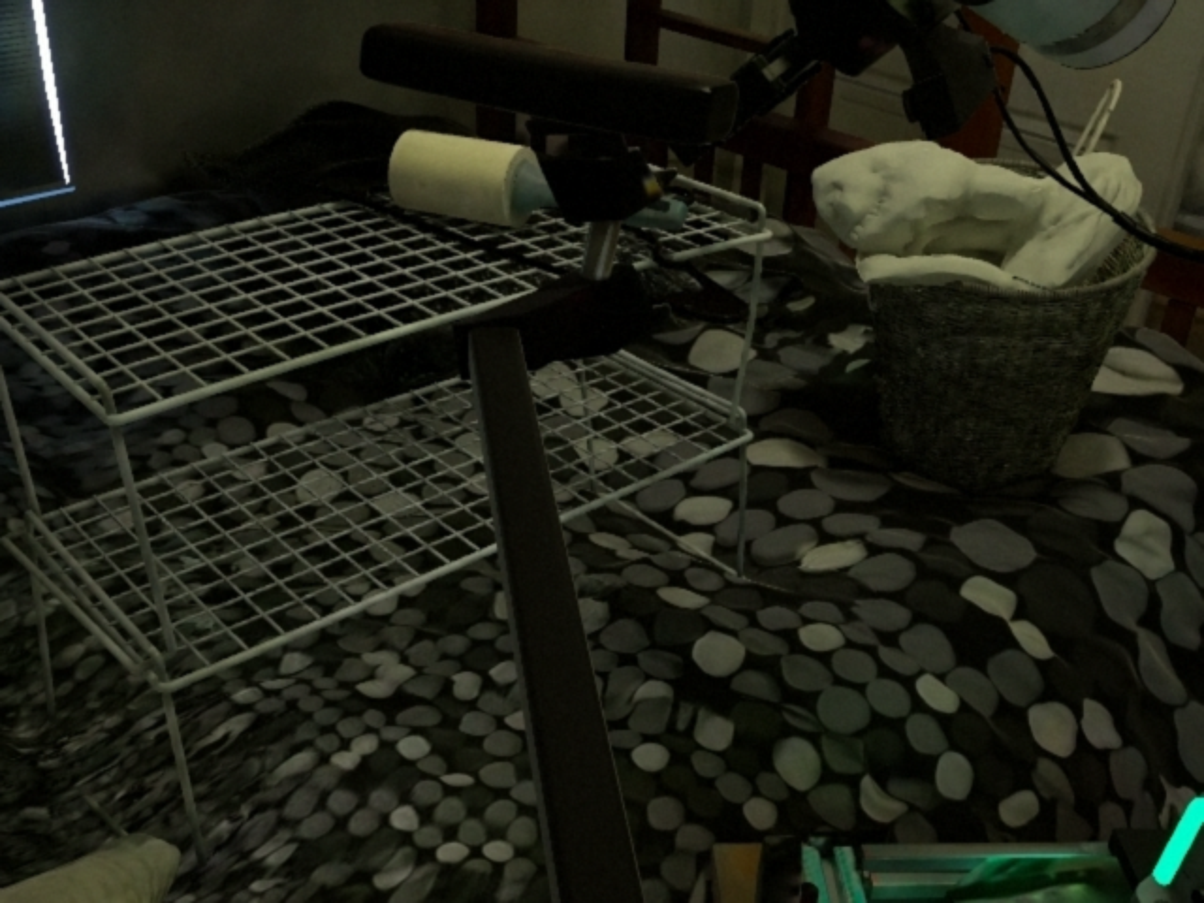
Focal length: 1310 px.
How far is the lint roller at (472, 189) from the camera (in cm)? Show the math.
Real span: about 6.0 cm
Edges: (468, 218), (481, 139)
Span in pixels = sqrt((481 - 468)^2 + (218 - 139)^2) = 80 px
Distance from the camera = focal length * real span / span in pixels = 1310 * 6.0 / 80 = 98.2 cm
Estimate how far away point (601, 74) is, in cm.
55.1
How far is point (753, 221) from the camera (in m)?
1.818
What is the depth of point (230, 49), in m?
2.129
